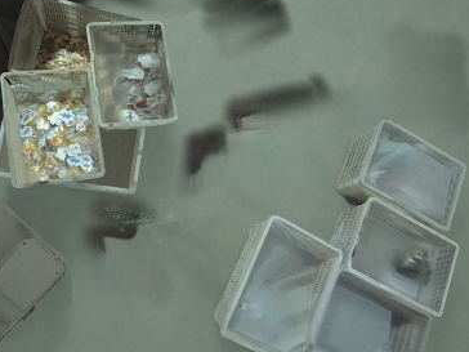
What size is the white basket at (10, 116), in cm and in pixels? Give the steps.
Physical size: about 47.7 cm
Edges: (45, 69), (59, 182)
Size in the image = sqrt((59 - 45)^2 + (182 - 69)^2) = 114 px
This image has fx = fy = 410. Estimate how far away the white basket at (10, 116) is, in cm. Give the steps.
Depth = focal length * physical size / size in the image = 410 * 47.7 / 114 = 171.6 cm
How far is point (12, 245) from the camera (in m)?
1.769
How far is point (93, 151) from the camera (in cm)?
179.7
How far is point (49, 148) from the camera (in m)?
1.776
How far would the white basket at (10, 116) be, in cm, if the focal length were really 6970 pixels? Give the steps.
Depth = focal length * physical size / size in the image = 6970 * 47.7 / 114 = 2916.4 cm
